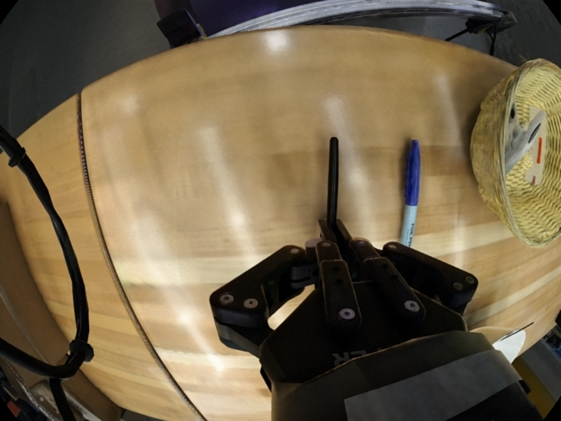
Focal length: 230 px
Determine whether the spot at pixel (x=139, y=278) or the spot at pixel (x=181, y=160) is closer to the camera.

That would be the spot at pixel (x=181, y=160).

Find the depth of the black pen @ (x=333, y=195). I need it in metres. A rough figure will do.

I'd estimate 0.15 meters.

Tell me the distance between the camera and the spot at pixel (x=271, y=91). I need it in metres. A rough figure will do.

I'd estimate 0.15 meters.

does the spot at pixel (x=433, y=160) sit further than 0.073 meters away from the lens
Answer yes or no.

yes

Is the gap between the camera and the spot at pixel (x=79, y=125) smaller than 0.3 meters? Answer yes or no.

yes

